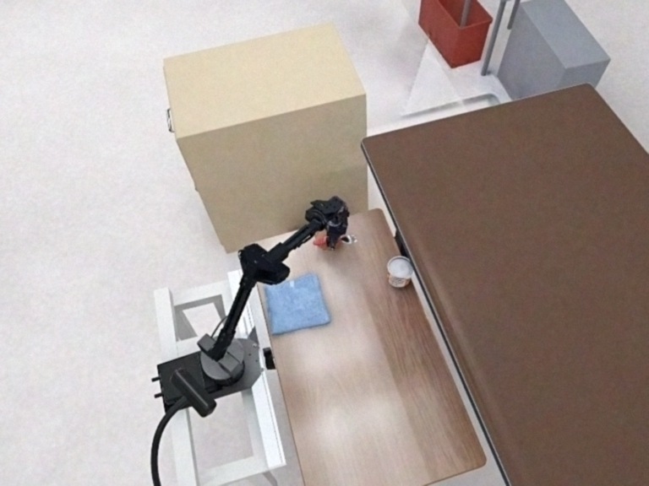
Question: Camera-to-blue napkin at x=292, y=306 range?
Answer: Roughly 130 centimeters.

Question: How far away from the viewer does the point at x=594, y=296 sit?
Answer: 118 centimeters, roughly.

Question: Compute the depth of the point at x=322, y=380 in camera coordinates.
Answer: It's about 122 centimeters away.

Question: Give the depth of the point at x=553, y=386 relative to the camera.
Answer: Estimated at 108 centimeters.

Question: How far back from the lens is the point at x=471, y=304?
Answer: I'd estimate 118 centimeters.

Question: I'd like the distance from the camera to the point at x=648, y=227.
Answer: I'd say 127 centimeters.

